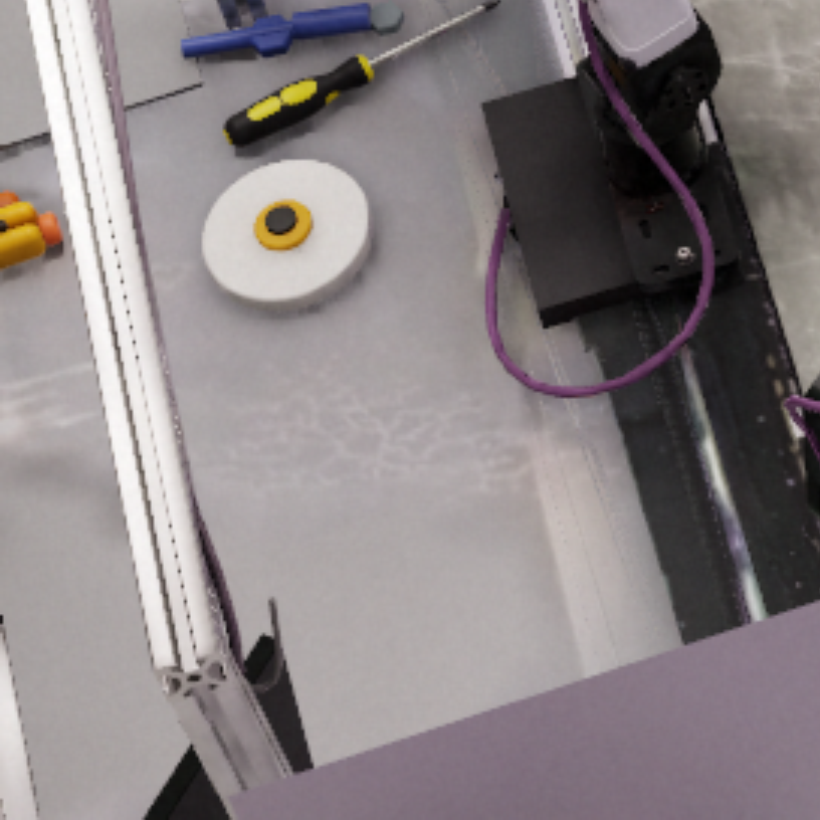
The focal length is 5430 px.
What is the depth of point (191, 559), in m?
2.385
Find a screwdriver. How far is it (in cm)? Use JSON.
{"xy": [305, 100], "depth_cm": 369.9}
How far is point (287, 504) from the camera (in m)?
3.538
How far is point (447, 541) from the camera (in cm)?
350.2
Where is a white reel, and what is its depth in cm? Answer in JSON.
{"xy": [318, 224], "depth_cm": 364.5}
